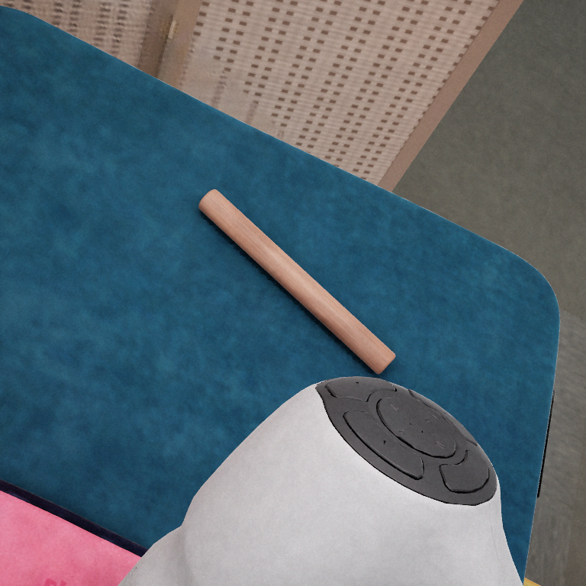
Find the depth of the brown wooden stick @ (249, 231). (in inches) No need to be exact. About 32 inches
Which is the more faraway one, the spot at (480, 283) or the spot at (190, 477)? The spot at (480, 283)
distance camera the spot at (158, 154)
(in inches) No need to be exact. About 34 inches
Can you tell me whether the spot at (140, 165) or the spot at (287, 46) is closer to the camera? The spot at (140, 165)
What is the distance between the camera and the spot at (512, 363)? (in inches) No need to be exact. About 34 inches
